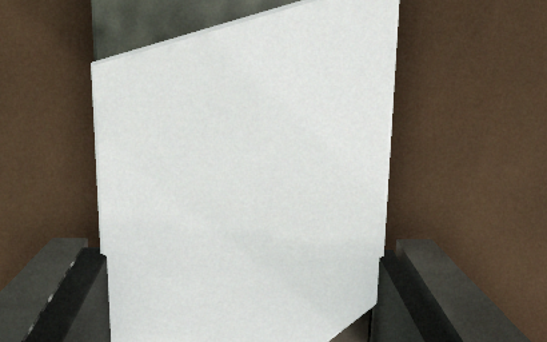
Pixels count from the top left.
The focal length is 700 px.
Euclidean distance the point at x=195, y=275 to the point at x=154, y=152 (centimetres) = 1.5
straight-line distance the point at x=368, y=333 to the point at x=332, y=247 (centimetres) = 1.2
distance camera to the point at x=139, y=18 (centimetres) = 7.1
